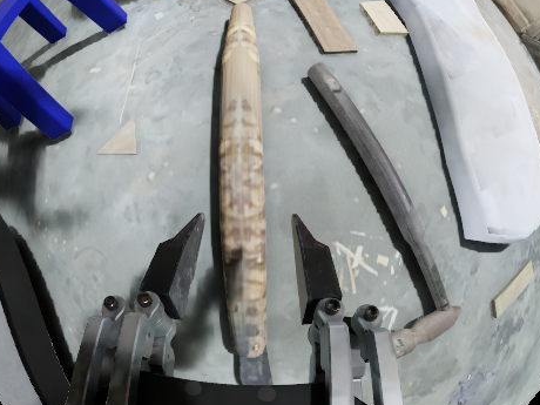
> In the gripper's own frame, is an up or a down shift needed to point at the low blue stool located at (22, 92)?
For pointing at the low blue stool located at (22, 92), the required vertical shift in the end effector's frame is up.
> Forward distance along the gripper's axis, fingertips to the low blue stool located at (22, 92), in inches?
2.8 inches in the pointing direction.
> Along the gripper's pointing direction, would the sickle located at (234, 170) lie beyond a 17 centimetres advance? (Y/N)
N.
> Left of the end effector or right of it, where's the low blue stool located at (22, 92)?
Looks like left.
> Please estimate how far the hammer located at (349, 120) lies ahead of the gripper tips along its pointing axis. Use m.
The hammer located at (349, 120): 0.117 metres.
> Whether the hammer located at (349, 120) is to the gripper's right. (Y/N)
Y.
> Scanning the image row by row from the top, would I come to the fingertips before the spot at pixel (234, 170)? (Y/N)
N.
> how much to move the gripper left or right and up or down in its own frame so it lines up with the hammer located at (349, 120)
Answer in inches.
Go 3.7 inches to the right and 1.0 inches up.
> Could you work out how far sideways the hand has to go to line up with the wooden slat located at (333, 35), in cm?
That's 9.9 centimetres to the right.
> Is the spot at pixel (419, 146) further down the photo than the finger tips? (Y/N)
N.
